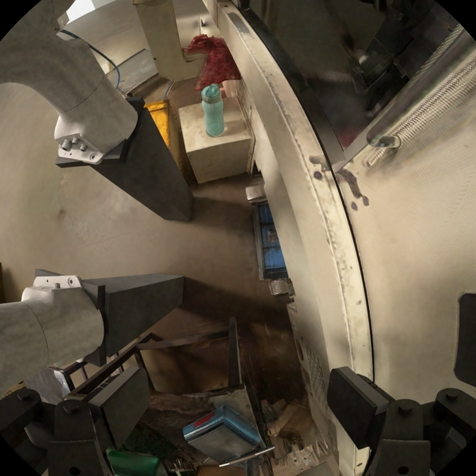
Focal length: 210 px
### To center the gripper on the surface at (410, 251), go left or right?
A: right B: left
A

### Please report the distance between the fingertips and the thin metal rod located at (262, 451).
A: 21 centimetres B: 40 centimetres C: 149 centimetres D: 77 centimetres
B

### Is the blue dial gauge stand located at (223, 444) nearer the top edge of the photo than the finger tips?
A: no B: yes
A

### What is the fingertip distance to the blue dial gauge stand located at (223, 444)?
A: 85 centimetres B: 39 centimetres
B

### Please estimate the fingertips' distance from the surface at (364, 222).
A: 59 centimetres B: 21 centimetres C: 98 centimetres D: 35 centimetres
B

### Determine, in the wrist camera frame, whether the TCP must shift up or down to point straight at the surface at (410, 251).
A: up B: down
A

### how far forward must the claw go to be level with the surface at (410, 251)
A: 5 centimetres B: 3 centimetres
A

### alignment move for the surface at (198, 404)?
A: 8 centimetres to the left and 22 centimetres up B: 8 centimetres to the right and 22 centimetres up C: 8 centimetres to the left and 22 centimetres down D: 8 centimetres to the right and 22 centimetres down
C

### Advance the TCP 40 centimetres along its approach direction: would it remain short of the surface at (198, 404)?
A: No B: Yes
A

